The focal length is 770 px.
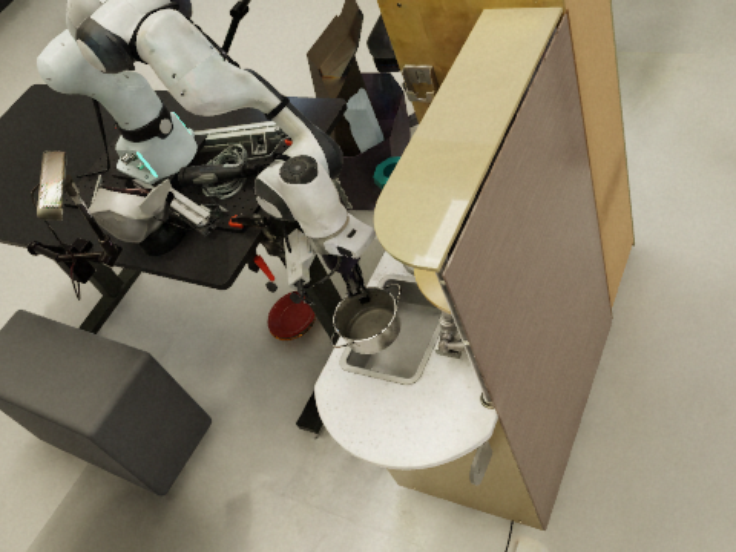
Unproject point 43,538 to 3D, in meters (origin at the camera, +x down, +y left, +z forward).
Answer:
(0.763, 0.941, 2.255)

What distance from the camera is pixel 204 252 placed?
1.722m

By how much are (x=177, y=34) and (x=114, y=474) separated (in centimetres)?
147.4

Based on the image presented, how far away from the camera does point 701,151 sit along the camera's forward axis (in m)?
2.380

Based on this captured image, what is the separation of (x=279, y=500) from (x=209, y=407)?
428mm

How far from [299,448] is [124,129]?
0.978 m

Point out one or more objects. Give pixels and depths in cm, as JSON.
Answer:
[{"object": "silver metal pot", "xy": [348, 316], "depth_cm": 156.5}, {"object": "packing paper", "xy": [365, 124], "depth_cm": 242.2}, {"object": "grey cable", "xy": [220, 158], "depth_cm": 187.3}, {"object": "cardboard box", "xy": [325, 62], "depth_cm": 236.3}]

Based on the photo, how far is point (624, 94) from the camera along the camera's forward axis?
2.649 metres

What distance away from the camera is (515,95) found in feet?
4.194

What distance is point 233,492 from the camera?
2146 millimetres

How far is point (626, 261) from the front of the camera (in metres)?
2.176

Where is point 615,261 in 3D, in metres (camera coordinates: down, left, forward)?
(-0.039, -0.664, 2.059)

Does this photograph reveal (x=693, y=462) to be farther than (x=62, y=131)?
No

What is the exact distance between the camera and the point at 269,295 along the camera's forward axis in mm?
2588

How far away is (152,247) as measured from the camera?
5.736 ft

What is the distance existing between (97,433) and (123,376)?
156mm

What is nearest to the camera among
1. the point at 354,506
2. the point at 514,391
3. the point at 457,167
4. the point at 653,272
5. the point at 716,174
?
the point at 457,167

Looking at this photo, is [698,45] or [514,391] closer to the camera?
[514,391]
